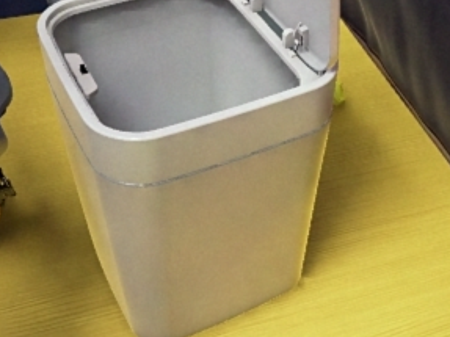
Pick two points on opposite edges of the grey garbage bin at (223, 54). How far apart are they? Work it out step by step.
Real size ≈ 24.3 cm
Opposite edges: (44, 58), (338, 58)
Size in the image = 338 - 44 = 294 px
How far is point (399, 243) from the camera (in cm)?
84.4
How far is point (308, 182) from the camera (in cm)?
66.0
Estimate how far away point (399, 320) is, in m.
0.76
